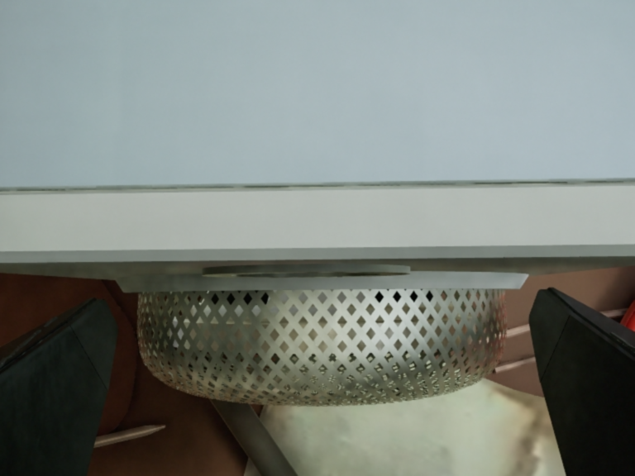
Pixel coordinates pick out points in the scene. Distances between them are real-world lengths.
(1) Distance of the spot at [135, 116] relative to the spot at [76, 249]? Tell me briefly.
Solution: 0.6 inches or so.
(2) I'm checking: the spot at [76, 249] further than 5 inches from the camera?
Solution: No
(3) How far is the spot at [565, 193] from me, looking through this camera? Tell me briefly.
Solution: That's 3.1 inches.
